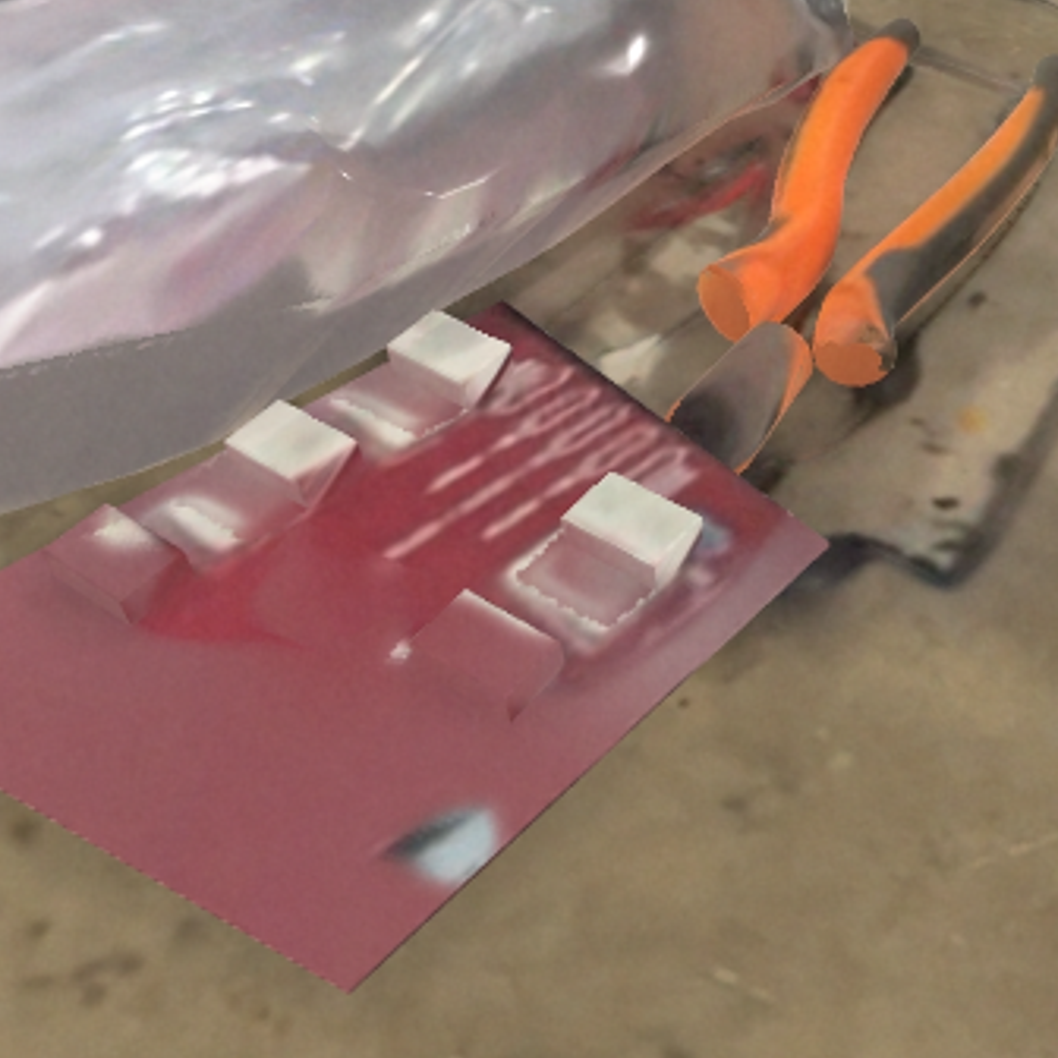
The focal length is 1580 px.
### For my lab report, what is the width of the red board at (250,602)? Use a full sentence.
Side to side, the width of the red board at (250,602) is about 132 millimetres.

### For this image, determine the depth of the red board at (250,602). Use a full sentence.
The camera sees the red board at (250,602) at a depth of 291 millimetres.

